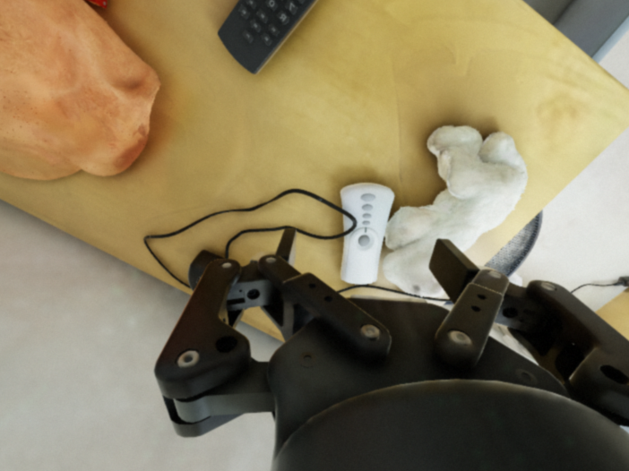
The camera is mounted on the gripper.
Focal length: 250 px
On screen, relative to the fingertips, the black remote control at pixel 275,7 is higher.
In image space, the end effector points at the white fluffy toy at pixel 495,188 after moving up.
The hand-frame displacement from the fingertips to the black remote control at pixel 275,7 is 2.8 inches to the left, 6.3 inches up and 5.6 inches forward.
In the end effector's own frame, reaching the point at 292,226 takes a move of 2.5 inches to the left, 2.3 inches down and 6.2 inches forward.
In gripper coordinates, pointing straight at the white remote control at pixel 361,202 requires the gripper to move down.
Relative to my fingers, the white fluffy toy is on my right.
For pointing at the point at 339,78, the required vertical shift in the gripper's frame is up.
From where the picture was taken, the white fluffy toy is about 8.8 inches away.
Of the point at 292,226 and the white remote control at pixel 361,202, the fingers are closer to the white remote control at pixel 361,202.
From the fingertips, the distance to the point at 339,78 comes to 7.8 inches.
